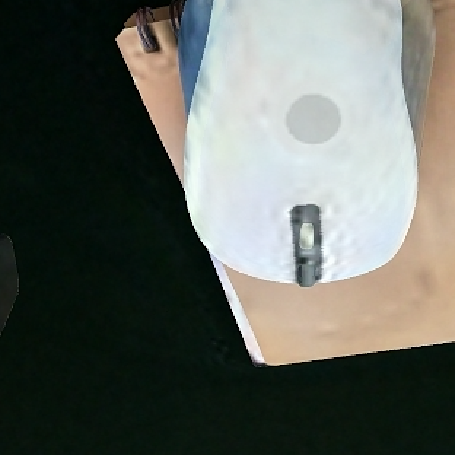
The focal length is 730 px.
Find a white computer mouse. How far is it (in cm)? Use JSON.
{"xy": [304, 76], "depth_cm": 14.3}
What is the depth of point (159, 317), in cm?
26.2
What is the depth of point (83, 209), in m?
0.224
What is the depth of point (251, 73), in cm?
14.4
